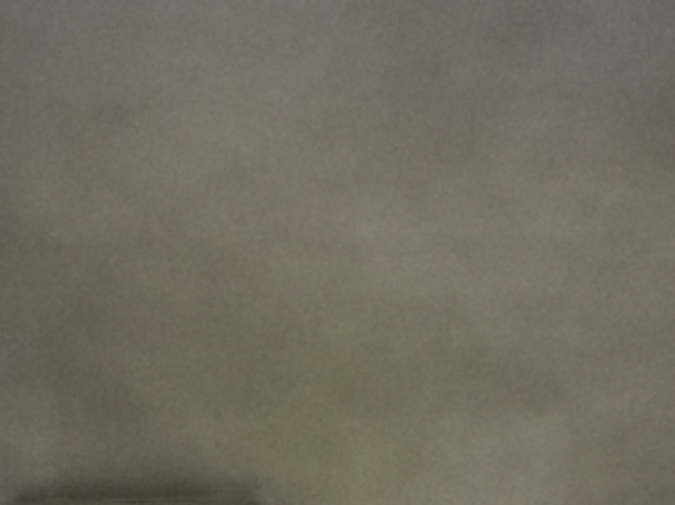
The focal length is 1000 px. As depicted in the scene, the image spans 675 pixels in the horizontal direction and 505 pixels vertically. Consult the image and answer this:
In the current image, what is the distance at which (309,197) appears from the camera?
0.188ft

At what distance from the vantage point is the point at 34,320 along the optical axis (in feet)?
0.193

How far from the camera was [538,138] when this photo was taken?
0.057 m

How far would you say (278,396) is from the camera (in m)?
0.061

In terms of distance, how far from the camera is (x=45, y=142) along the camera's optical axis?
5.5 cm

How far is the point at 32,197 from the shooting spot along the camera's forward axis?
56 millimetres

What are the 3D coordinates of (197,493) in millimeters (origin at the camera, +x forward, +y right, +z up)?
(63, -9, -16)

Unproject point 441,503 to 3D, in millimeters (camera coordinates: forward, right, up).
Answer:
(64, 7, -16)

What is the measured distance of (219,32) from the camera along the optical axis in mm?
54

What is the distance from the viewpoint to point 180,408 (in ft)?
0.201

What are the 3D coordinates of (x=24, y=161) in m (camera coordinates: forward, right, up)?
(0.056, -0.017, 0.005)

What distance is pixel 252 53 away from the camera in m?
0.054
